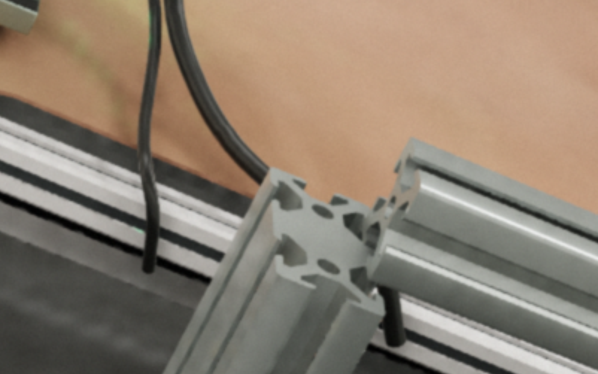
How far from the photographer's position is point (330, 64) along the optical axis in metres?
1.220

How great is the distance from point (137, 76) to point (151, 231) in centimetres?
11.9

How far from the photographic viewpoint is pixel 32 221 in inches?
41.38

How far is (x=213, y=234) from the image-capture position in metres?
1.018

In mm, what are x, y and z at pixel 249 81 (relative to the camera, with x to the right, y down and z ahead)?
(-25, -53, 1151)

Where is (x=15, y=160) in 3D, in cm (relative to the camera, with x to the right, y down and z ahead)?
(-12.3, -1.2, 100.1)

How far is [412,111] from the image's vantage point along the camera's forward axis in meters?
1.217

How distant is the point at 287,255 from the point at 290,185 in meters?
0.042

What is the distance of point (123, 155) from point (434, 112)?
24.4 centimetres

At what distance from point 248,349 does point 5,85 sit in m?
0.300

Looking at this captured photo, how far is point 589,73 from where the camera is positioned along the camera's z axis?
1.407m

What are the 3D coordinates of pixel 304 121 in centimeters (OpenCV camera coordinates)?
(0.3, -3.3, 113.9)

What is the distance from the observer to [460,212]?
30.01 inches

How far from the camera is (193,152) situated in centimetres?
104.8

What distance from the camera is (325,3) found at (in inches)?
51.13

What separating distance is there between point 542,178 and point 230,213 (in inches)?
9.57

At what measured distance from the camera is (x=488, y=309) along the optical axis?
78.0 cm
